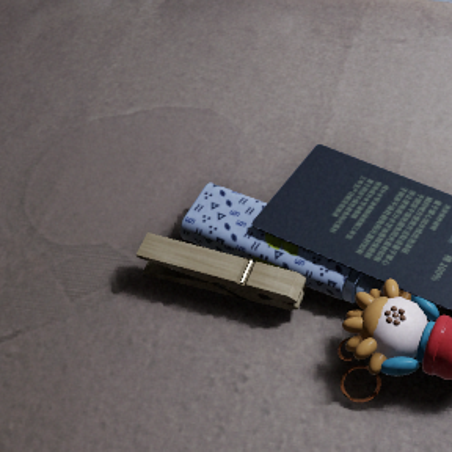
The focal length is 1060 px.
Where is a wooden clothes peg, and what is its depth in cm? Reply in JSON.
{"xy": [190, 267], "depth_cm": 38.5}
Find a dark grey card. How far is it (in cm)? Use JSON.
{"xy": [408, 234], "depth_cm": 39.3}
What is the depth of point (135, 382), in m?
0.376
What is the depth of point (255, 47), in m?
0.464
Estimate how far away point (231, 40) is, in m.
0.467
